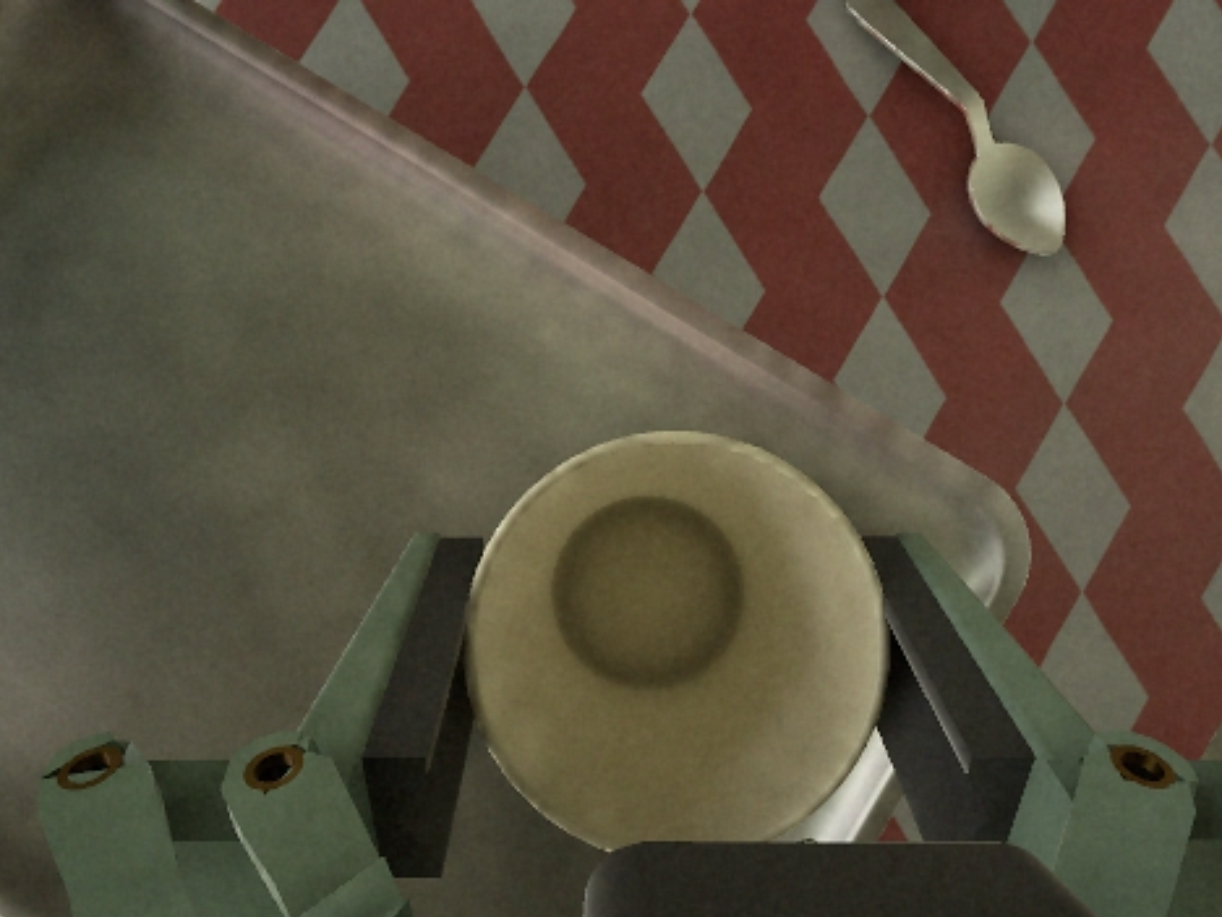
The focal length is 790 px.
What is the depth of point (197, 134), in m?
0.234
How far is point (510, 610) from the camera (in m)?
0.148
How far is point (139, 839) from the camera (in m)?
0.077
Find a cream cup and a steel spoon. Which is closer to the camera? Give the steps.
Cream cup: pixel (659, 651), depth ≈ 20.6 cm
Steel spoon: pixel (1032, 212), depth ≈ 33.0 cm
Depths: 20.6 < 33.0
Answer: cream cup
